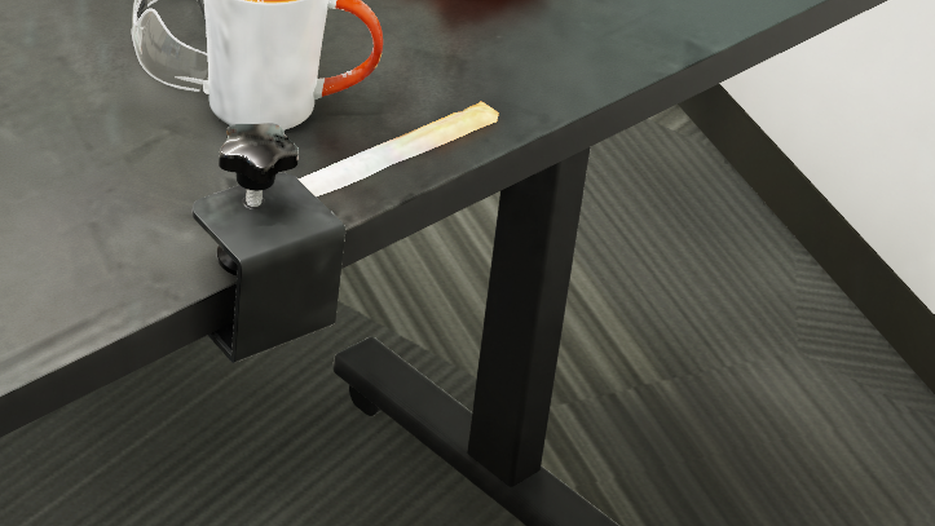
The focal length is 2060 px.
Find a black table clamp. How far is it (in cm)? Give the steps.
Location: (285, 253)
Opposite edges: (256, 124), (284, 343)
Apparent size = √((284 − 256)² + (343 − 124)²) = 221 px
Physical size ≈ 14.3 cm
Depth = focal length × physical size / apparent size = 2060 × 14.3 / 221 = 133.3 cm
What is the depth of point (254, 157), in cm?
124.0
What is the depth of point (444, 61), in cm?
151.1
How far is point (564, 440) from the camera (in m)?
2.384
